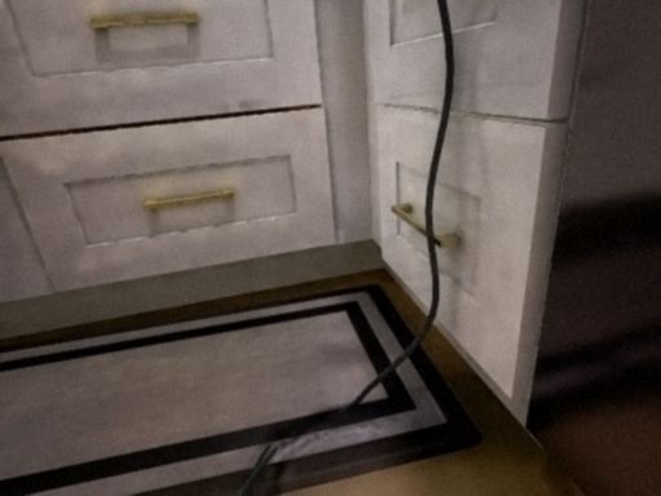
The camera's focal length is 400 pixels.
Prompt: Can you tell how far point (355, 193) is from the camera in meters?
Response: 0.794 metres, roughly.

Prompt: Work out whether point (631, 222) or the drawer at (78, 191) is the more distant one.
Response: The drawer at (78, 191) is further away.

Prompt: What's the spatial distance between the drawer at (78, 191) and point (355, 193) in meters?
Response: About 0.492 metres apart.

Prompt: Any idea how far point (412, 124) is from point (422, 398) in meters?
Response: I'd say 0.381 metres.

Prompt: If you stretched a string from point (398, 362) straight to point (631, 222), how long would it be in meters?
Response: The distance is about 0.305 metres.

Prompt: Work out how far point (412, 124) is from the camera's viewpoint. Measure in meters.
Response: I'd say 0.520 metres.

